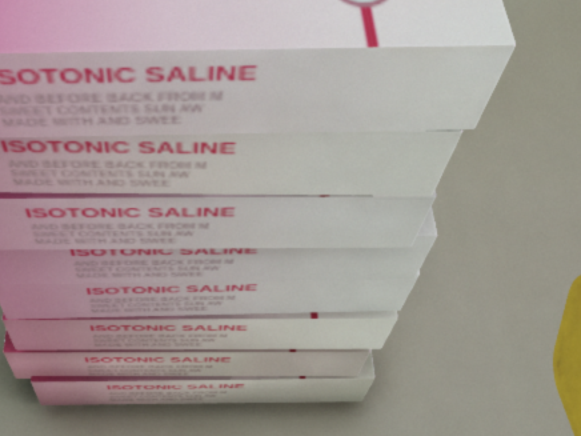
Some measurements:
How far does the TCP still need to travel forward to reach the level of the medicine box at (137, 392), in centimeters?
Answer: 13.9
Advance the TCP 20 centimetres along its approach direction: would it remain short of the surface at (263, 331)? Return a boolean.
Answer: False
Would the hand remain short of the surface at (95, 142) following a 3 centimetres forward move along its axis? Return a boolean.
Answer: True
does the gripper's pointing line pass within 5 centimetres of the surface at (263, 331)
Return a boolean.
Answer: False
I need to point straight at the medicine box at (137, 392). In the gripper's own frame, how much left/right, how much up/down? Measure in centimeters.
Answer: left by 1.9; down by 13.2
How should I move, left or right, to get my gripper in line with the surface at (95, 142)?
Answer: left
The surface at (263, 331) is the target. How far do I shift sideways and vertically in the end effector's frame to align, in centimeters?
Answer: right by 1.9; down by 9.1
